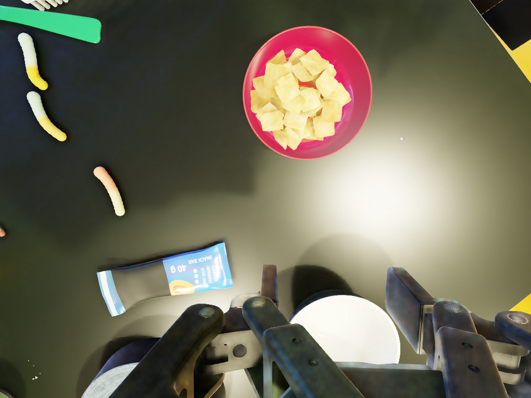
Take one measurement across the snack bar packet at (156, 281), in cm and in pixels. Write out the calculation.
True size ~ 13.9 cm
Edge pixels: (102, 295), (228, 265)
Apparent size = sqrt((228 - 102)**2 + (295 - 265)**2) = 130 px
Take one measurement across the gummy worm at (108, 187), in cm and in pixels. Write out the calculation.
True size ~ 5.6 cm
Edge pixels: (97, 166), (123, 213)
Apparent size = sqrt((123 - 97)**2 + (213 - 166)**2) = 54 px
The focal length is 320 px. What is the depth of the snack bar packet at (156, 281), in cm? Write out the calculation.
Depth = focal length * true size / apparent size = 320 * 13.9 / 130 = 34.2 cm
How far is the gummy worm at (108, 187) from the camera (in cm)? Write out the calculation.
Depth = focal length * true size / apparent size = 320 * 5.6 / 54 = 33.2 cm
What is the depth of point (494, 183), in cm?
34.9
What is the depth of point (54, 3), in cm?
31.9
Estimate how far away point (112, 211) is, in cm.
35.4
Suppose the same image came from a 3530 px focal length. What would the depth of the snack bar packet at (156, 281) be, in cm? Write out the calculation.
Depth = focal length * true size / apparent size = 3530 * 13.9 / 130 = 377.4 cm
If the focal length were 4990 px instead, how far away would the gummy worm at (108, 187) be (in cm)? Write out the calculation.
Depth = focal length * true size / apparent size = 4990 * 5.6 / 54 = 517.5 cm
